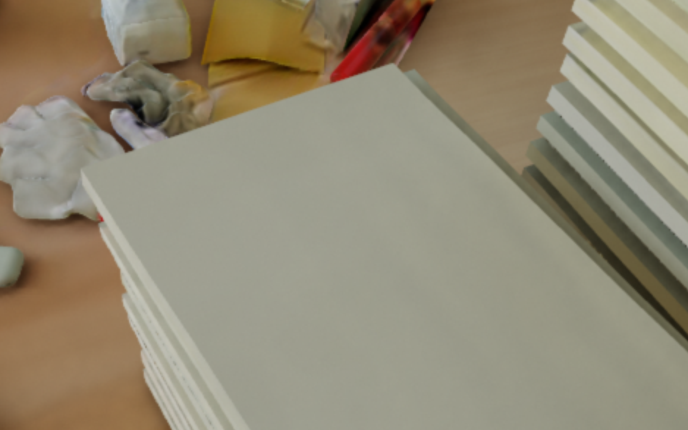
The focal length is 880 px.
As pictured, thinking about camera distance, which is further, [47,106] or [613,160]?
[47,106]

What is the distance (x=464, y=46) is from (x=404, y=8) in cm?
10.2

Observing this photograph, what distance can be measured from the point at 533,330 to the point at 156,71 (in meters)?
0.72

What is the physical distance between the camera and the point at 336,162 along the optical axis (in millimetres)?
633

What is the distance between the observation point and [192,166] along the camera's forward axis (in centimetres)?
61.9

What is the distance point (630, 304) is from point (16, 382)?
0.58 metres

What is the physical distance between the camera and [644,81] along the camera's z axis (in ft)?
2.06

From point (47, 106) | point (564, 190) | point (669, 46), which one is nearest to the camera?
point (669, 46)

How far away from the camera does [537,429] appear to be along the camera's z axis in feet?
1.64

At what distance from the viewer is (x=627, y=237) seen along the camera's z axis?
697mm

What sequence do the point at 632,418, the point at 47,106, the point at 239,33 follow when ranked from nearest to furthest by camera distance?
the point at 632,418
the point at 47,106
the point at 239,33

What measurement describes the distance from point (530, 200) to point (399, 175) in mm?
95

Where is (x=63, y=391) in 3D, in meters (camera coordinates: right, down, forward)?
(-0.269, 0.169, 0.846)

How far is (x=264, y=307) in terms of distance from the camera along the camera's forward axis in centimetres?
54.3

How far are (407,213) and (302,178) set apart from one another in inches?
3.07

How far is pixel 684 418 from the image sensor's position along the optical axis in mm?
513

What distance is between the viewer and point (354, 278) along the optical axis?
1.851 feet

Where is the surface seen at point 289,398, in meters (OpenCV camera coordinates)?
(-0.031, 0.105, 0.503)

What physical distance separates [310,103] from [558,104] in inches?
8.07

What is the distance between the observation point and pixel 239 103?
1.14 m

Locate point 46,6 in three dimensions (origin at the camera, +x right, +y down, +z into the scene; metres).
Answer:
(-0.418, -0.292, 1.247)

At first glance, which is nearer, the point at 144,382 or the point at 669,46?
the point at 669,46

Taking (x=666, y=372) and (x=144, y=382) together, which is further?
(x=144, y=382)
